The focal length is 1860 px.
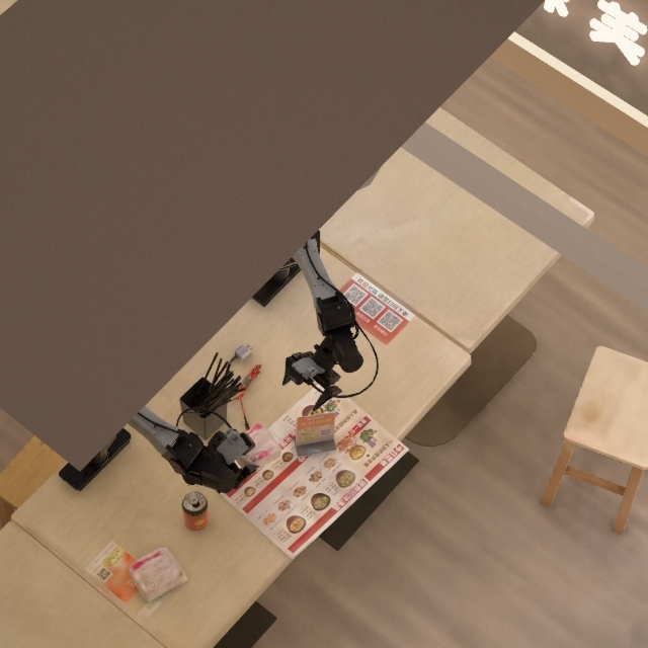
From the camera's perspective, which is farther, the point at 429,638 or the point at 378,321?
the point at 429,638

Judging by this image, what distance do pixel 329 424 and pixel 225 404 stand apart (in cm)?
26.5

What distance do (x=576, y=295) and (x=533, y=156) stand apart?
0.54 metres

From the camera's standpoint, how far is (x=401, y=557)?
5.35 metres

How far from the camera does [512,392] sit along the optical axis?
563.1 cm

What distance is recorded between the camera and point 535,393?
5.63m

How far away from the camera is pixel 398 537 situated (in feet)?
17.67

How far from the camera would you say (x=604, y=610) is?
5290 millimetres

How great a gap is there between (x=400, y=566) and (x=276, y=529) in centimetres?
85.4

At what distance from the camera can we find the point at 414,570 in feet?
17.50

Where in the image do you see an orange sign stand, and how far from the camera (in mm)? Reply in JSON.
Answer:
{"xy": [320, 431], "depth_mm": 4646}

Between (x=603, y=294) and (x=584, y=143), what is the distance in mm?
576

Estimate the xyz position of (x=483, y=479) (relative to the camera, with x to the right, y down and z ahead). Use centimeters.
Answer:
(47.1, 45.9, 548.4)

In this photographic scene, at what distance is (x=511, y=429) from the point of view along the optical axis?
556.8cm

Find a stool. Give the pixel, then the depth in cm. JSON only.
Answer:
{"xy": [600, 408], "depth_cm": 511.4}

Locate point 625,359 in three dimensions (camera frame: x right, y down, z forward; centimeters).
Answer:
(84.3, 10.1, 519.2)

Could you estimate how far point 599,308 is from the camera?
5786 mm

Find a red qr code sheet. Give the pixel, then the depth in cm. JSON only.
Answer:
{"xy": [362, 295], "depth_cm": 492.0}

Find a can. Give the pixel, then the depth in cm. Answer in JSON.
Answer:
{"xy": [196, 506], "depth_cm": 448.3}

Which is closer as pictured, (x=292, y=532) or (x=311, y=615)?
(x=292, y=532)

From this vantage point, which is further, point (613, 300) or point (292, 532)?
point (613, 300)
